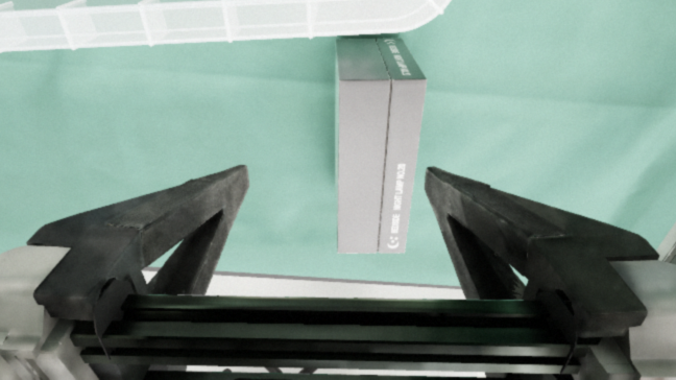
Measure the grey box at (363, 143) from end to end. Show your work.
Real size ≈ 16.0 cm
Opposite edges: (363, 38), (363, 253)
Size in pixels = 253 - 38 = 215 px
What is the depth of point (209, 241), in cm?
13.7
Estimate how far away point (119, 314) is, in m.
0.087
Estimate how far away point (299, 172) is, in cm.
37.4
